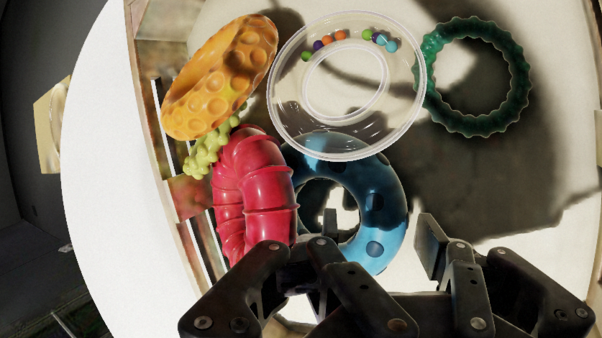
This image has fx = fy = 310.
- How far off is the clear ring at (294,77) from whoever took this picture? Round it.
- about 6 in
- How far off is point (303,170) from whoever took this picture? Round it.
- about 7 in
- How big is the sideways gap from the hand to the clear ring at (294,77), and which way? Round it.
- left: 2 in
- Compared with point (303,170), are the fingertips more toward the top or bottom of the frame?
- bottom
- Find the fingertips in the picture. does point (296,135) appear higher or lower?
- higher
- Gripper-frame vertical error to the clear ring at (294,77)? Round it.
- up: 3 in
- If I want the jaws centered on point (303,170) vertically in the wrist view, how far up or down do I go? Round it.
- up: 1 in
